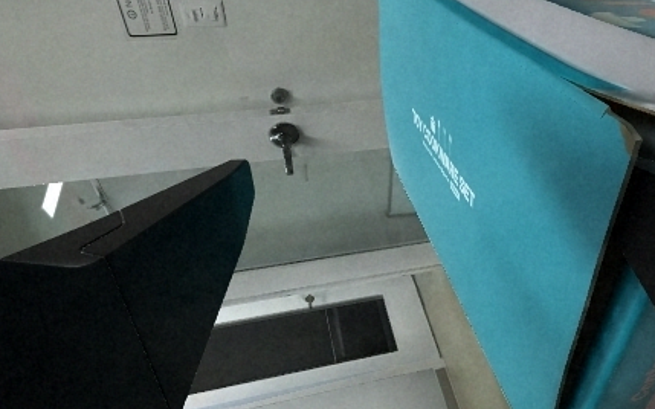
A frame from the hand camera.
how about the spot at pixel 336,95, is it farther than 220 cm from the camera
(Y/N) -> N
how about the spot at pixel 532,235, is it farther than 30 cm from the camera
(Y/N) -> N
how about the spot at pixel 587,351, is it farther than 20 cm from the camera
(Y/N) -> N
how about the spot at pixel 490,199, is it farther than 30 cm from the camera
(Y/N) -> N
how about the spot at pixel 306,60, is it farther than 300 cm from the camera
(Y/N) -> N
how about the spot at pixel 409,55, is it farther than 10 cm from the camera
(Y/N) -> Y
distance from camera to the spot at pixel 414,112 (centimetres)? -> The depth is 24.2 cm.
